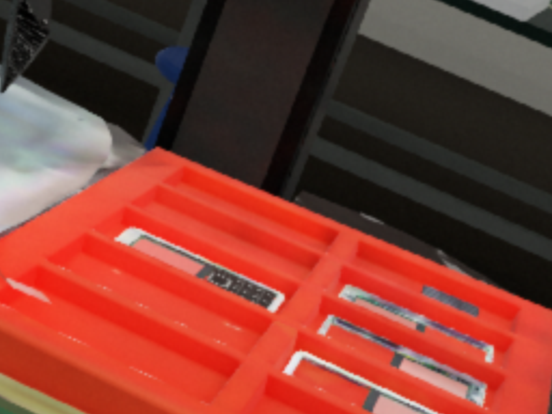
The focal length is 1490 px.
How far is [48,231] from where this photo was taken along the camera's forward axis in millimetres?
1006

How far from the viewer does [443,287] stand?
1244mm

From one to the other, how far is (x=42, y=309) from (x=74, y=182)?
0.661ft

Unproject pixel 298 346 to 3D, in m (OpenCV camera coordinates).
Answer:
(0.015, 0.095, 1.011)

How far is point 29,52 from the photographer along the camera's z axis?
41.91 inches

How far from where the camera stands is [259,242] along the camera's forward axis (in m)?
1.181

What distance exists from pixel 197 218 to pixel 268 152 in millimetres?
364

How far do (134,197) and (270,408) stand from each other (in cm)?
27.7

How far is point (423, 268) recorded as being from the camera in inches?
49.04

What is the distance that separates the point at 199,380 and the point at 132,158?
0.373 metres

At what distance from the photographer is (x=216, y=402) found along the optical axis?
2.847ft

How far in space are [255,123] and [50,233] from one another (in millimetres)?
561

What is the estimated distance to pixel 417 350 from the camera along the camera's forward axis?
1.083 meters

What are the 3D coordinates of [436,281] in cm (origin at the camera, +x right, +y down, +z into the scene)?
(13.4, 6.2, 124.5)

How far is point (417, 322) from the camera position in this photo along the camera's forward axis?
1150mm

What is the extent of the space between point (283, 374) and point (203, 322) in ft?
0.288

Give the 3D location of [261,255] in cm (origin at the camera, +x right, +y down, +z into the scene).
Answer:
(-1.1, 3.8, 116.8)

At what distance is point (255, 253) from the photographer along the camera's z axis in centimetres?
116.7
